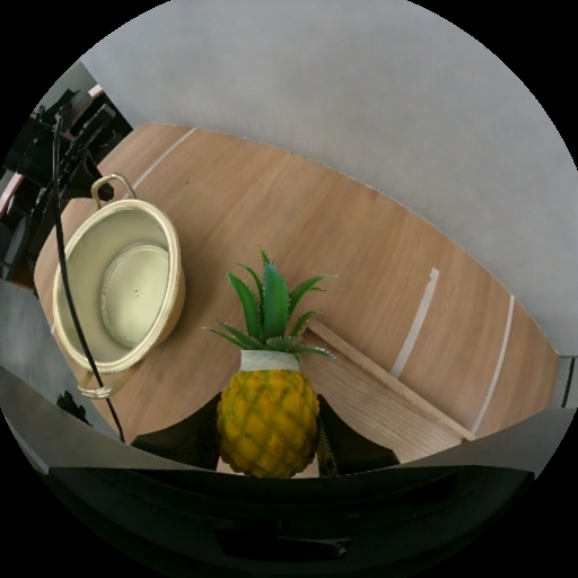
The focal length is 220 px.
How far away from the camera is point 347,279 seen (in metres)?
0.21

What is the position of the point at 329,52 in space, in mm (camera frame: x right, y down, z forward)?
(34, -201, 100)

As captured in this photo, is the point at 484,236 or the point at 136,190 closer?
the point at 484,236

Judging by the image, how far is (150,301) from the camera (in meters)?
0.20

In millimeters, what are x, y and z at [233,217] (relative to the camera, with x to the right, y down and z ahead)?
(-65, -83, 235)

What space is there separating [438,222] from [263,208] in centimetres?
22.2

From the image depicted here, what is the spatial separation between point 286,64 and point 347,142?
112mm

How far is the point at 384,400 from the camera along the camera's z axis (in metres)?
0.17

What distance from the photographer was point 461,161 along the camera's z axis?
13.0 centimetres

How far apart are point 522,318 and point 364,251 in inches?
11.86

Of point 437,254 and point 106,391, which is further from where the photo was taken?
point 437,254

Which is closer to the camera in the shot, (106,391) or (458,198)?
(106,391)

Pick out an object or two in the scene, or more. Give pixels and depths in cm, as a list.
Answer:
- yellow pineapple (261,422): 8.0 cm

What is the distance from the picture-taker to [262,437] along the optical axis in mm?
77

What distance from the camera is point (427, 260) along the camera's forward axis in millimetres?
218

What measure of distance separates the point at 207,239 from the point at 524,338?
0.48 metres

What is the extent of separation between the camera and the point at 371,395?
0.17m

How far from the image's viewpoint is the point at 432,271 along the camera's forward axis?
0.21 meters
